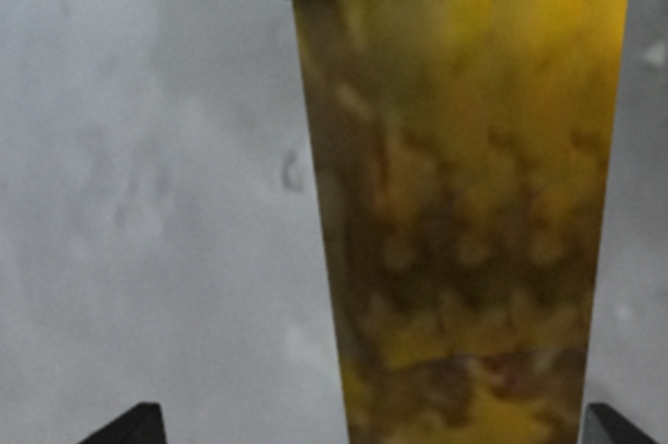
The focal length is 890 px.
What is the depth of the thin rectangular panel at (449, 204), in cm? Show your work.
True size: about 4.5 cm
Edge pixels: (317, 201), (604, 208)
Apparent size = sqrt((604 - 317)^2 + (208 - 201)^2) = 287 px
Depth = focal length * true size / apparent size = 890 * 4.5 / 287 = 14.0 cm
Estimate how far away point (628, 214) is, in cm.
30.2
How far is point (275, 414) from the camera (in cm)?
39.5
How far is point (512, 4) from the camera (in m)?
0.133
